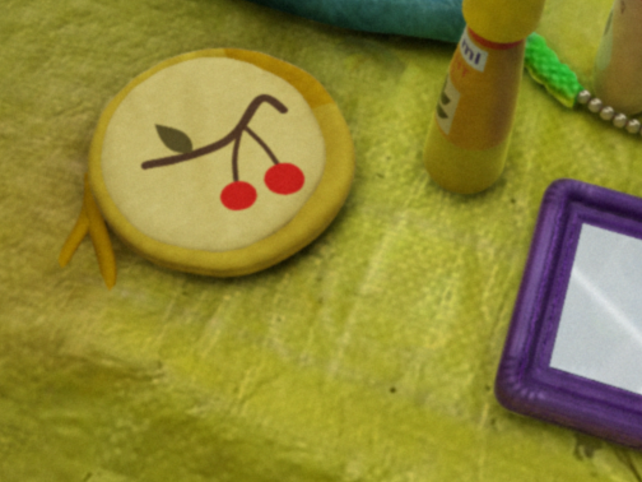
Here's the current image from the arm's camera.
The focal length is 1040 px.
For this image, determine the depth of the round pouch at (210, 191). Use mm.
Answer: around 368 mm
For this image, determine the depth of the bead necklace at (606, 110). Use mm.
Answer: around 398 mm
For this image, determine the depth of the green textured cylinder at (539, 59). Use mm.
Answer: around 405 mm
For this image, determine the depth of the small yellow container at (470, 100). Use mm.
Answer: around 341 mm
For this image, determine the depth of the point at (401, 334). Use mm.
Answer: around 367 mm
